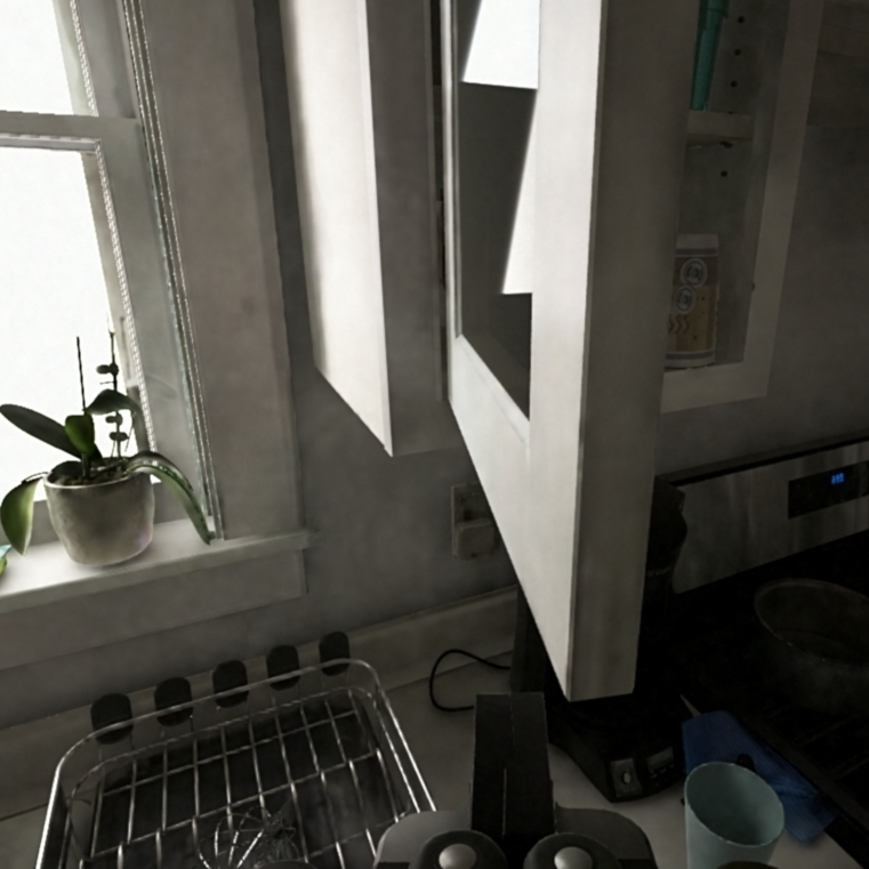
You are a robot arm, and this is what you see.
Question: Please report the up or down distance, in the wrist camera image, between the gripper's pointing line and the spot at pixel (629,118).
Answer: up 12.4 centimeters

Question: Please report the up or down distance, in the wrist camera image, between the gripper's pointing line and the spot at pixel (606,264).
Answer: up 9.7 centimeters

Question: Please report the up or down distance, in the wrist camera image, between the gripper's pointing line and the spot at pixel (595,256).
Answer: up 9.9 centimeters

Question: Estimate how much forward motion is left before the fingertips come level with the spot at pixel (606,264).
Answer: 1.8 centimeters

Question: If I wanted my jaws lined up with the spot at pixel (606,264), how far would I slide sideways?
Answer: right 2.0 centimeters

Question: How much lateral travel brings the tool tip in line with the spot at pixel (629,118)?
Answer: right 2.3 centimeters

